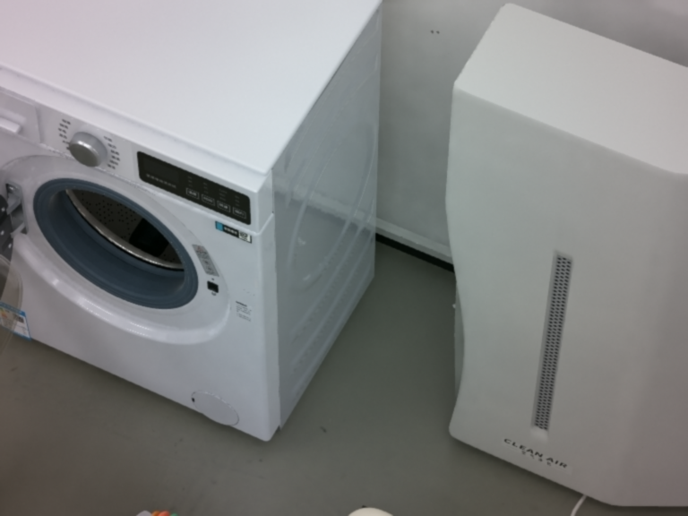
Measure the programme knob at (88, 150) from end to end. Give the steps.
Physical size: about 6.3 cm
Edges: (71, 139), (103, 160)
Apparent size = sqrt((103 - 71)^2 + (160 - 139)^2) = 38 px
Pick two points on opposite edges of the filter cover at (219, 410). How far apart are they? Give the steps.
Physical size: about 9.8 cm
Edges: (192, 394), (237, 421)
Apparent size = sqrt((237 - 192)^2 + (421 - 394)^2) = 52 px
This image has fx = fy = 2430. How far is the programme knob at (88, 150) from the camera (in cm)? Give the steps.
Distance = focal length * physical size / apparent size = 2430 * 6.3 / 38 = 402.9 cm
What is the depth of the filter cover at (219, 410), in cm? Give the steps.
Distance = focal length * physical size / apparent size = 2430 * 9.8 / 52 = 458.0 cm
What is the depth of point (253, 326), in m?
4.24
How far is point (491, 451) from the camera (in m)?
4.54
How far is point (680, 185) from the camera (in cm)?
368.2
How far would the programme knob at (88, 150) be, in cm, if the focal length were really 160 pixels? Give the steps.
Distance = focal length * physical size / apparent size = 160 * 6.3 / 38 = 26.5 cm
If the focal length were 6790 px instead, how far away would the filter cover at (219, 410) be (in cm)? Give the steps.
Distance = focal length * physical size / apparent size = 6790 * 9.8 / 52 = 1279.7 cm
